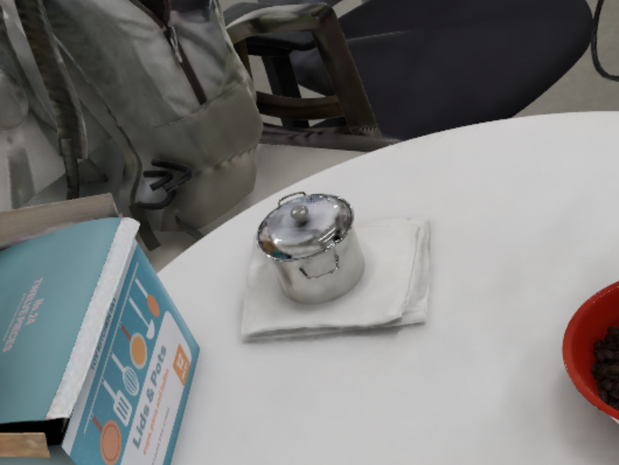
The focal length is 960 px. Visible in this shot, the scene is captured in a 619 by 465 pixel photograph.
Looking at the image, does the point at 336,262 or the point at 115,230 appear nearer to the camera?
the point at 115,230

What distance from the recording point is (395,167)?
108.5 cm

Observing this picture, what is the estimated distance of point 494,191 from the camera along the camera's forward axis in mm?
1003

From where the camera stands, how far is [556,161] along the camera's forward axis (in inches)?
39.82

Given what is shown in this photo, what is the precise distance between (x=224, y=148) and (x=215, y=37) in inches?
6.36

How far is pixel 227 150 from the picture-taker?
1405 mm

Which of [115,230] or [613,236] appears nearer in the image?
[115,230]

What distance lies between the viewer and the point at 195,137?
136.4cm

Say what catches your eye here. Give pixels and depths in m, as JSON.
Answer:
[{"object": "blue box", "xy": [35, 367], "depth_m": 0.704}, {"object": "white towel", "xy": [393, 304], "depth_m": 0.886}, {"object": "backpack", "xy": [144, 12], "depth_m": 1.258}]

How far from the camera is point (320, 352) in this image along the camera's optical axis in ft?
2.931

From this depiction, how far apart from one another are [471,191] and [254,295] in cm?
25.6

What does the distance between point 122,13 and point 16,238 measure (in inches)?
18.64

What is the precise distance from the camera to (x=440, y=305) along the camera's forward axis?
89.6 centimetres

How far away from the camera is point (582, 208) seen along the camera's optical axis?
0.945 metres

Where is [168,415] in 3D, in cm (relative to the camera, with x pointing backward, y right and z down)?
(-84.6, -12.6, 16.4)

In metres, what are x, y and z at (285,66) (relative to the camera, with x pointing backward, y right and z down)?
(-1.654, -0.042, -0.285)

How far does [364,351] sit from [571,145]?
1.104 ft

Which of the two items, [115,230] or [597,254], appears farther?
[597,254]
